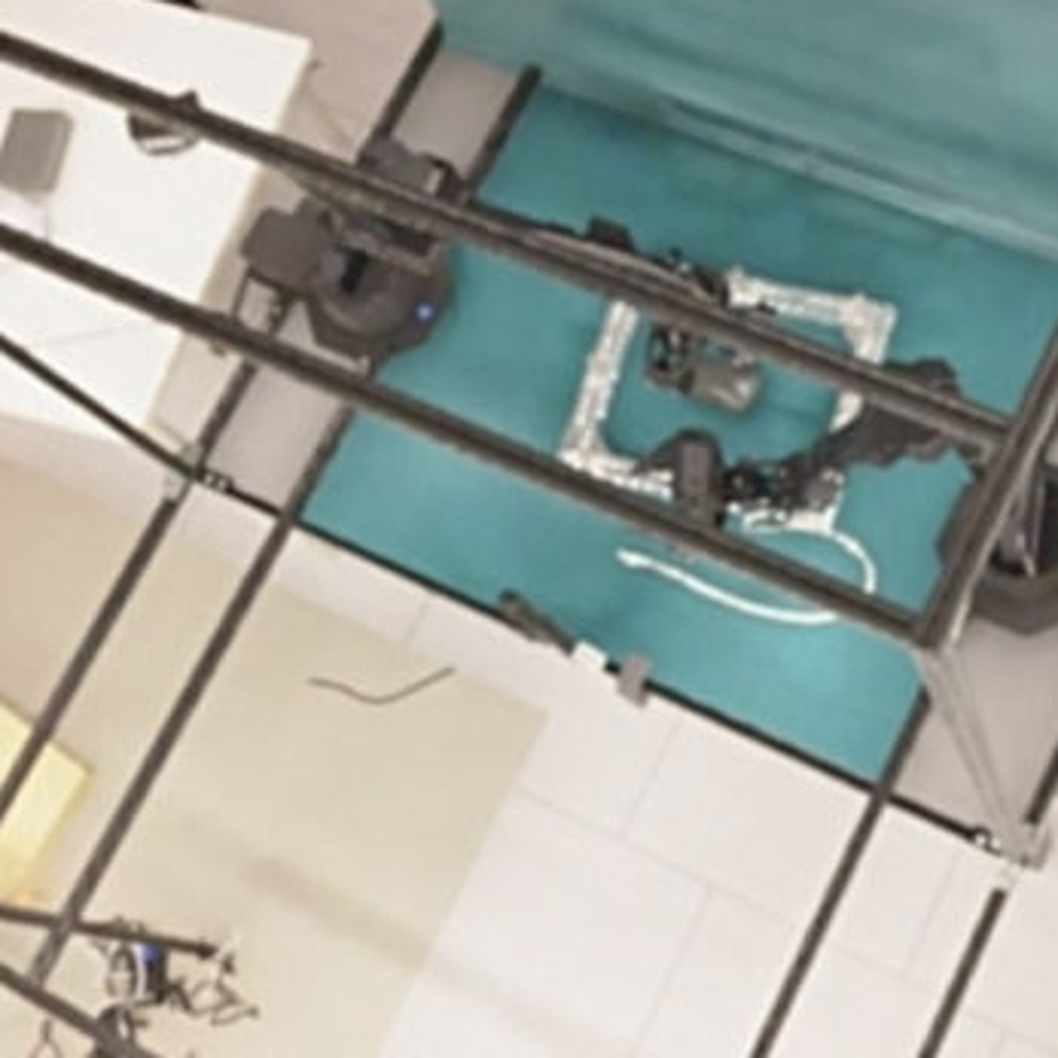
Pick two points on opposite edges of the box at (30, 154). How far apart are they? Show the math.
Real size ~ 12.8 cm
Edge pixels: (20, 191), (44, 109)
Size in pixels = sqrt((44 - 20)**2 + (191 - 109)**2) = 85 px
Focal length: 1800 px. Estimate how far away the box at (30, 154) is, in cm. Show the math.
Depth = focal length * real size / size in pixels = 1800 * 12.8 / 85 = 271.1 cm
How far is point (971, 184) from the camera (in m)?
2.238
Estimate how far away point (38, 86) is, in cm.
269.5
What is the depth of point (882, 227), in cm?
232.3
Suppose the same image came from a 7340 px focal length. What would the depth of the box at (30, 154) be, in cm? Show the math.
Depth = focal length * real size / size in pixels = 7340 * 12.8 / 85 = 1105.3 cm
